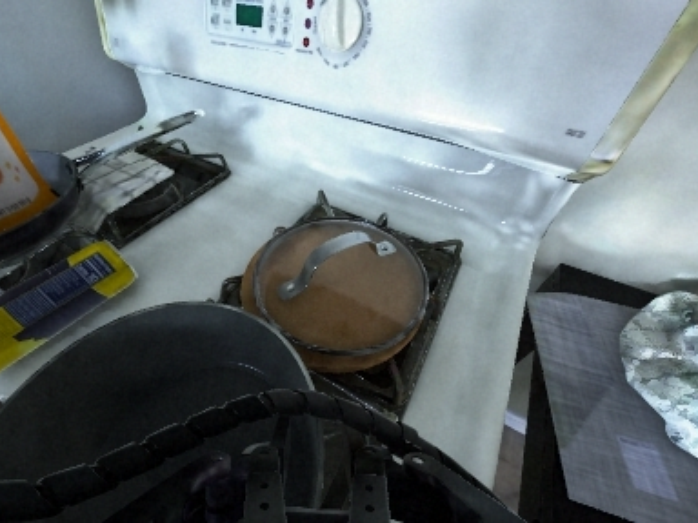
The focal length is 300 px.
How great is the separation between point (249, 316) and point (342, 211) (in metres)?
0.286

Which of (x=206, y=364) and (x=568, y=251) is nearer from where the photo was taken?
(x=206, y=364)

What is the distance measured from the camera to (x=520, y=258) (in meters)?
0.387

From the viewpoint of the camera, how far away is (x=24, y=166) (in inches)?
12.13

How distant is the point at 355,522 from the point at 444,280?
30.7cm

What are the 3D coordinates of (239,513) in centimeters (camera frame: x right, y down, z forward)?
(-4.3, 9.7, 11.0)

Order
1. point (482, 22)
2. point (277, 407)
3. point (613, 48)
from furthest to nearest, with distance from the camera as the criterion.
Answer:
point (482, 22) > point (613, 48) > point (277, 407)

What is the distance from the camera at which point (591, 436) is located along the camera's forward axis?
16.72 inches

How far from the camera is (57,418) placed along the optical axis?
0.512ft

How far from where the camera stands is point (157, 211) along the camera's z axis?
1.444 feet

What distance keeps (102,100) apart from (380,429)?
2.461ft

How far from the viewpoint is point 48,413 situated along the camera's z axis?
5.89 inches

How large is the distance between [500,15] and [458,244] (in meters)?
0.217

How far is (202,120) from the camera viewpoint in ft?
1.778

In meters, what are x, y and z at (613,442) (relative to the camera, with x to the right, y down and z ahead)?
(0.334, 0.233, 0.424)

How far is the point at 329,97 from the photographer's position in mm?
366

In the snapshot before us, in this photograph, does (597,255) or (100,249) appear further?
(597,255)
